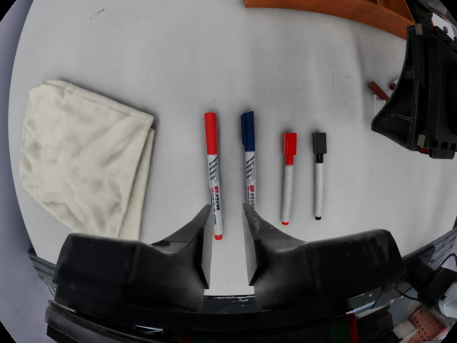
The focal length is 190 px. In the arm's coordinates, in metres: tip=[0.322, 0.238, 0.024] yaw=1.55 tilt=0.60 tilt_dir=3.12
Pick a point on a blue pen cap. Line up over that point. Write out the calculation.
Blue pen cap: pixel (248, 132)
Spot straight below the gripper: (226, 180)
Error right in the picture ~ 0.024 m
Error up in the picture ~ 0.052 m
Picture right, in the arm's axes = (cos(yaw), sin(yaw)) = (cos(1.55), sin(1.55)) = (0.021, 1.000)
Picture up, in the arm's axes = (-sin(yaw), cos(yaw)) = (-1.000, 0.021)
Move = error right * picture right + error up * picture up = 0.024 * (0.021, 1.000) + 0.052 * (-1.000, 0.021) = (-0.051, 0.025) m
Goal = tip + move = (0.322, 0.238) + (-0.051, 0.025) = (0.271, 0.263) m
Distance to move = sqrt((-0.051)**2 + 0.025**2) = 0.057 m
Already lined up (within 0.02 m)? 0.057 >= 0.02, so no
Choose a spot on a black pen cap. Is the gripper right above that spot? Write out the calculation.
Black pen cap: pixel (319, 148)
Spot straight below the gripper: (226, 180)
Error right in the picture ~ 0.101 m
Error up in the picture ~ 0.035 m
Picture right, in the arm's axes = (cos(yaw), sin(yaw)) = (cos(1.55), sin(1.55)) = (0.021, 1.000)
Picture up, in the arm's axes = (-sin(yaw), cos(yaw)) = (-1.000, 0.021)
Move = error right * picture right + error up * picture up = 0.101 * (0.021, 1.000) + 0.035 * (-1.000, 0.021) = (-0.033, 0.102) m
Goal = tip + move = (0.322, 0.238) + (-0.033, 0.102) = (0.289, 0.340) m
Distance to move = sqrt((-0.033)**2 + 0.102**2) = 0.107 m
Lined up (within 0.02 m)? 0.107 >= 0.02, so no
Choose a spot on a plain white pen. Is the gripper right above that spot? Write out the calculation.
Plain white pen: pixel (288, 203)
Spot straight below the gripper: (226, 180)
Error right in the picture ~ 0.069 m
Error up in the picture ~ -0.026 m
Picture right, in the arm's axes = (cos(yaw), sin(yaw)) = (cos(1.55), sin(1.55)) = (0.021, 1.000)
Picture up, in the arm's axes = (-sin(yaw), cos(yaw)) = (-1.000, 0.021)
Move = error right * picture right + error up * picture up = 0.069 * (0.021, 1.000) + (-0.026) * (-1.000, 0.021) = (0.027, 0.068) m
Goal = tip + move = (0.322, 0.238) + (0.027, 0.068) = (0.349, 0.306) m
Distance to move = sqrt(0.027**2 + 0.068**2) = 0.073 m
Lined up (within 0.02 m)? 0.073 >= 0.02, so no
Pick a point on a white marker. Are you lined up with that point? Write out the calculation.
White marker: pixel (321, 174)
Spot straight below the gripper: (226, 180)
Error right in the picture ~ 0.107 m
Error up in the picture ~ 0.005 m
Picture right, in the arm's axes = (cos(yaw), sin(yaw)) = (cos(1.55), sin(1.55)) = (0.021, 1.000)
Picture up, in the arm's axes = (-sin(yaw), cos(yaw)) = (-1.000, 0.021)
Move = error right * picture right + error up * picture up = 0.107 * (0.021, 1.000) + 0.005 * (-1.000, 0.021) = (-0.003, 0.107) m
Goal = tip + move = (0.322, 0.238) + (-0.003, 0.107) = (0.319, 0.345) m
Distance to move = sqrt((-0.003)**2 + 0.107**2) = 0.107 m
Lined up (within 0.02 m)? 0.107 >= 0.02, so no
